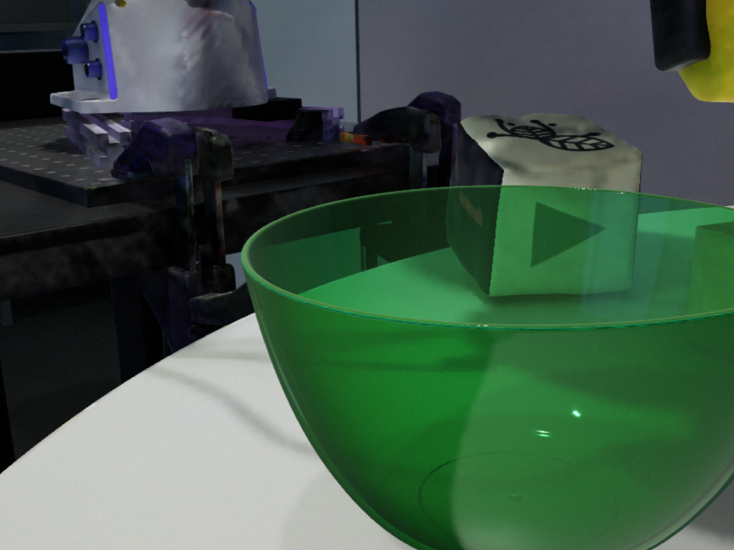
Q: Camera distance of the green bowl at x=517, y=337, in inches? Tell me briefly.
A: Around 6.7 inches.
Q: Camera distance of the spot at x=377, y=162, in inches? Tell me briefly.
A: Around 28.4 inches.
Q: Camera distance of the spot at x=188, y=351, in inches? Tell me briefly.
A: Around 15.9 inches.
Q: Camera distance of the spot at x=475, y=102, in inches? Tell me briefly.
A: Around 70.6 inches.
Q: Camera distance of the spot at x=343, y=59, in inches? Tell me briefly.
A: Around 81.7 inches.
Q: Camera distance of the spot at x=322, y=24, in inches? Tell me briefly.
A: Around 83.1 inches.
